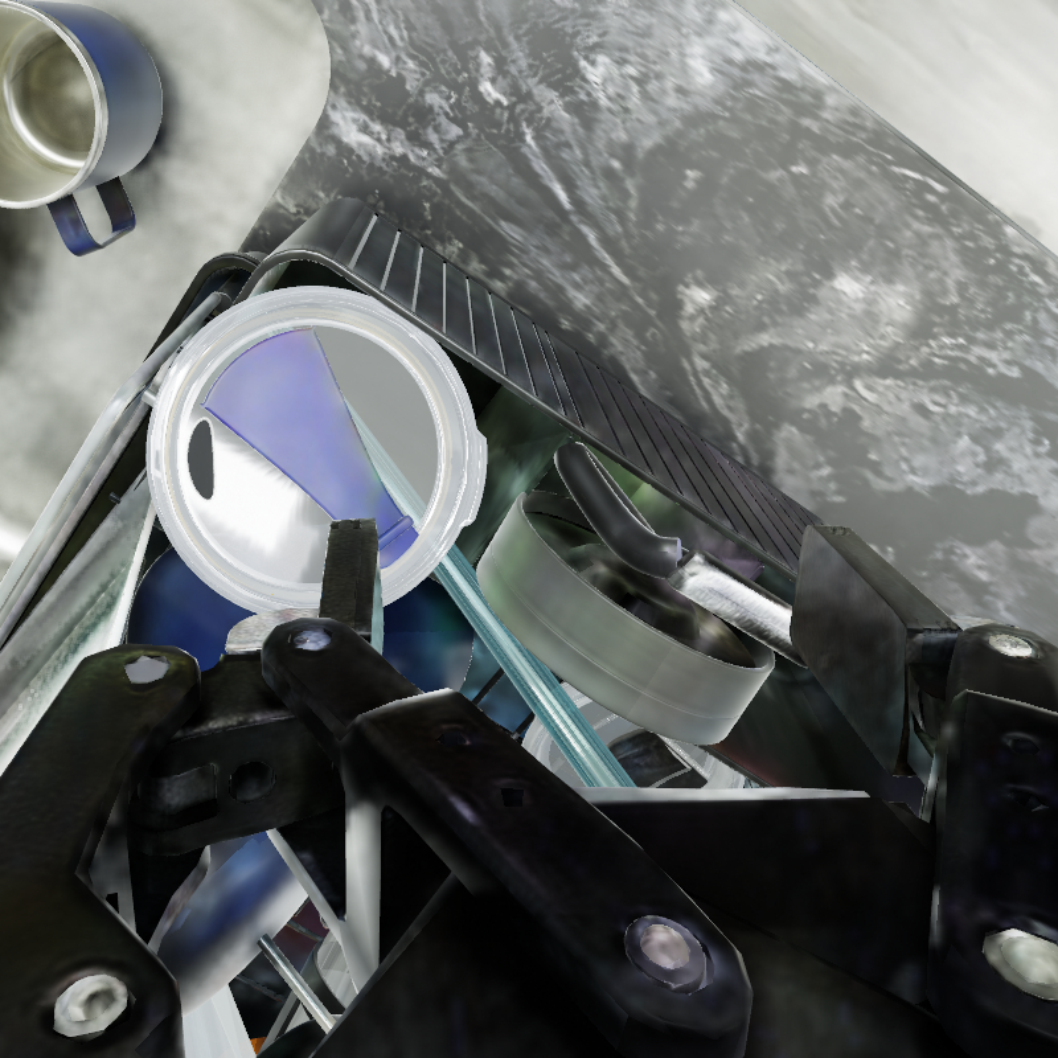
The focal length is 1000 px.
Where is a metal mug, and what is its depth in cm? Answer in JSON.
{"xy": [25, 93], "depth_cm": 52.4}
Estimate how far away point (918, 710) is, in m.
0.12
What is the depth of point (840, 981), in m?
0.07
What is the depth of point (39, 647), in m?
0.39
